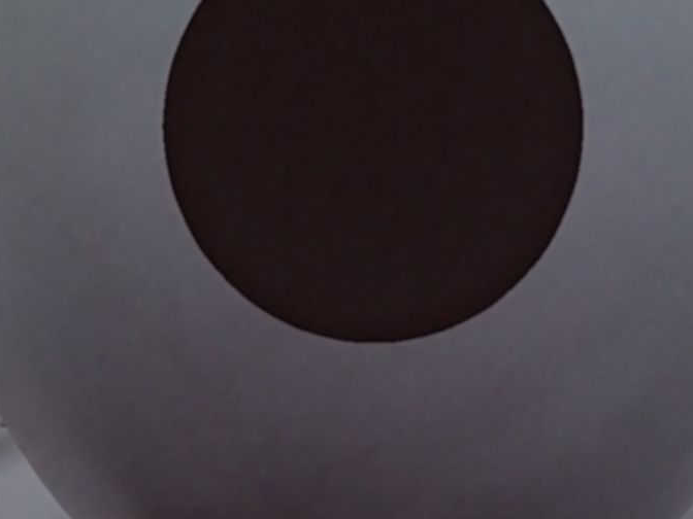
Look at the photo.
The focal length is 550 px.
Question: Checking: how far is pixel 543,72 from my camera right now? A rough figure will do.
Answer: about 2 cm

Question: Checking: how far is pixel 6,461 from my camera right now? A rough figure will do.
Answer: about 21 cm

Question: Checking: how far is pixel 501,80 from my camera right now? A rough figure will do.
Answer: about 2 cm

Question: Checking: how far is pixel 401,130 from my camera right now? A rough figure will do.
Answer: about 2 cm

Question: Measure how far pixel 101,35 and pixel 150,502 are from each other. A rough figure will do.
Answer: about 2 cm

